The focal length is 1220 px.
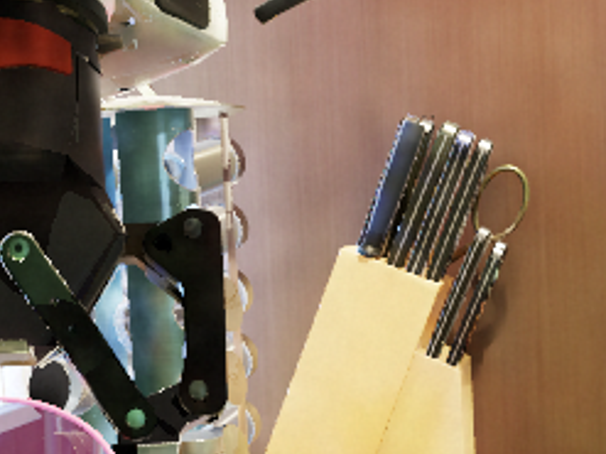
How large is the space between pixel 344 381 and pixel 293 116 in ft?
0.91

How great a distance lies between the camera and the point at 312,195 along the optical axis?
3.827ft

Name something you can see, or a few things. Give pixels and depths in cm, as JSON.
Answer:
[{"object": "kitchen knife", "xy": [415, 224], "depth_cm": 101.8}]

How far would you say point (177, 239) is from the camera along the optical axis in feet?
1.14

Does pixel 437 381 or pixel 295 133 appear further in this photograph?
pixel 295 133

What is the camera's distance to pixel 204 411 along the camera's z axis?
1.097ft

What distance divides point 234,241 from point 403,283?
0.15 m

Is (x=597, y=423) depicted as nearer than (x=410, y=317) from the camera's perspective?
No

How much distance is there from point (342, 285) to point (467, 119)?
21.6 centimetres

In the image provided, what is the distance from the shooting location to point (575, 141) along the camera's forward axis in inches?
43.96

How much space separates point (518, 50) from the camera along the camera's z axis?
44.33 inches

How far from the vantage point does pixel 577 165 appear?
3.662 feet

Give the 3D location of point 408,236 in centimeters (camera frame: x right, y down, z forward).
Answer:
(8.7, 0.9, 101.9)

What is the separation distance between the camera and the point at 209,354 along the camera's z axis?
339 millimetres

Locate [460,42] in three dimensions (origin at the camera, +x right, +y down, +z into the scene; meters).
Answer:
(0.142, -0.167, 1.137)

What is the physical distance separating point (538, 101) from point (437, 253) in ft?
0.65

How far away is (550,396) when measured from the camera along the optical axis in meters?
1.12

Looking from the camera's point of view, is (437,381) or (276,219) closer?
(437,381)
